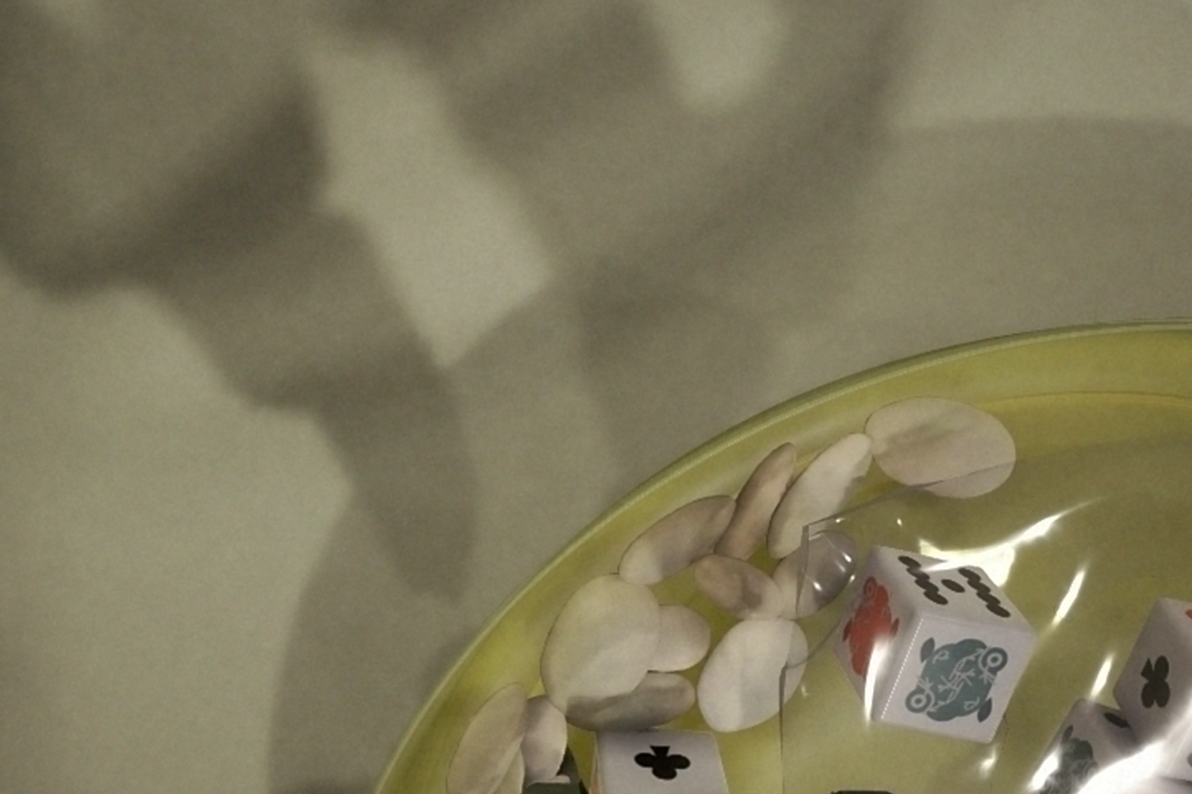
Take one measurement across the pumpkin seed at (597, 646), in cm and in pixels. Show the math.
Physical span: about 1.3 cm
Endpoints: (553, 624), (647, 671)
Span in pixels = sqrt((647 - 553)^2 + (671 - 624)^2) = 105 px
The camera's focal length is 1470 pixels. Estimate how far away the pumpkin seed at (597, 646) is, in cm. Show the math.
Depth = focal length * physical span / span in pixels = 1470 * 1.3 / 105 = 18.2 cm
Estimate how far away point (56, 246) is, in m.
0.172
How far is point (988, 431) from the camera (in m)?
0.174
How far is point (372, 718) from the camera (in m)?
0.194
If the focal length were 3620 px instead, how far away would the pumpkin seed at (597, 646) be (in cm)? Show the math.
Depth = focal length * physical span / span in pixels = 3620 * 1.3 / 105 = 44.8 cm
